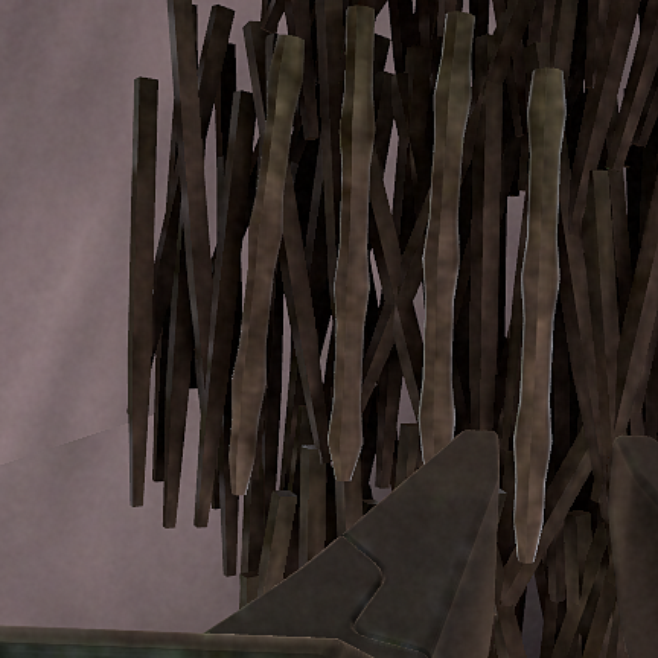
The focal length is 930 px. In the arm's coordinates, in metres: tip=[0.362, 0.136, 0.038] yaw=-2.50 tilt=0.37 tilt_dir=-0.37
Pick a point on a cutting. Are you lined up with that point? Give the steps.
Cutting: pixel (526, 440)
Spot straight below the gripper: (592, 416)
Gap right in the image ≈ -0.010 m
Gap up in the image ≈ -0.004 m
Image right, in the arm's axes = (cos(yaw), sin(yaw)) = (cos(-2.50), sin(-2.50)) = (-0.801, -0.598)
Image up, in the arm's axes = (-sin(yaw), cos(yaw)) = (0.598, -0.801)
Move = gap right * image right + gap up * image up = -0.010 * (-0.801, -0.598) + (-0.004) * (0.598, -0.801) = (0.006, 0.009) m
Target = tip + move = (0.362, 0.136) + (0.006, 0.009) = (0.368, 0.145) m
Length of the move = sqrt(0.006^2 + 0.009^2) = 0.011 m
Lined up (within 0.02 m)? 0.011 < 0.02, so yes
